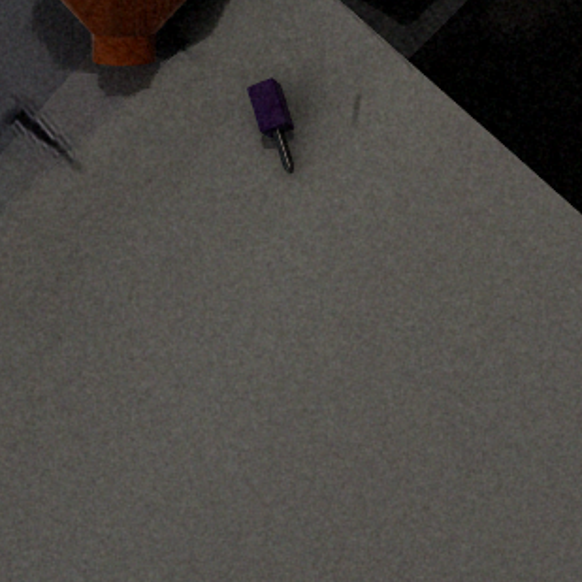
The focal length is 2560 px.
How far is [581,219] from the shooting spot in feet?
4.356

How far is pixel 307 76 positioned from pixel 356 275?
0.127 m

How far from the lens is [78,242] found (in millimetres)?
1433

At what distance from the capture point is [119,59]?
1.431 meters

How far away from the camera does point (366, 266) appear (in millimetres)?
1363

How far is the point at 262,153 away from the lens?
4.631 ft

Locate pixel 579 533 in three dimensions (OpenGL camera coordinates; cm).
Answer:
(14.2, -11.9, -126.7)

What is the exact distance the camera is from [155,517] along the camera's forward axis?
53.30 inches

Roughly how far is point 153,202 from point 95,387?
10.9 cm

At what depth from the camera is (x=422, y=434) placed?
1.316 meters

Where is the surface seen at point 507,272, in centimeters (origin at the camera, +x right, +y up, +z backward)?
(11.3, 1.0, -133.2)

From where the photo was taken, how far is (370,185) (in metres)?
1.380

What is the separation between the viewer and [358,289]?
136.0cm

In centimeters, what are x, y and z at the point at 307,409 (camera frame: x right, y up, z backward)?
(0.9, -6.2, -134.5)
